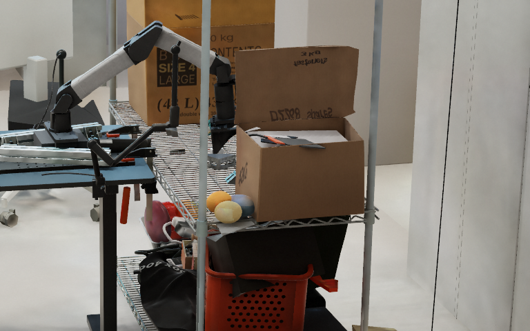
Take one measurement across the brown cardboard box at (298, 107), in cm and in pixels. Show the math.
True size ≈ 50.1 cm
Opposite edges: (297, 46), (300, 218)
Apparent size = √((300 - 297)² + (218 - 46)²) = 172 px
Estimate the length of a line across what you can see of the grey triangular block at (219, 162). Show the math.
True size ≈ 8.3 cm
Opposite edges: (209, 162), (235, 162)
Apparent size = 235 - 209 = 26 px
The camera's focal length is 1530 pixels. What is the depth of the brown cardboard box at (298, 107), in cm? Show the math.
Distance = focal length × true size / apparent size = 1530 × 50.1 / 172 = 445.7 cm
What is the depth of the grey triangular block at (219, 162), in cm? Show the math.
Distance = focal length × true size / apparent size = 1530 × 8.3 / 26 = 488.4 cm
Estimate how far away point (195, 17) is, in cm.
505.9
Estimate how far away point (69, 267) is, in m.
5.788
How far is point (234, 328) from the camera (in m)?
4.366
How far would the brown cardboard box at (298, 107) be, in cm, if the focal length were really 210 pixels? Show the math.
Distance = focal length × true size / apparent size = 210 × 50.1 / 172 = 61.2 cm
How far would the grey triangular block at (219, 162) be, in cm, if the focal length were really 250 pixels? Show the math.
Distance = focal length × true size / apparent size = 250 × 8.3 / 26 = 79.8 cm
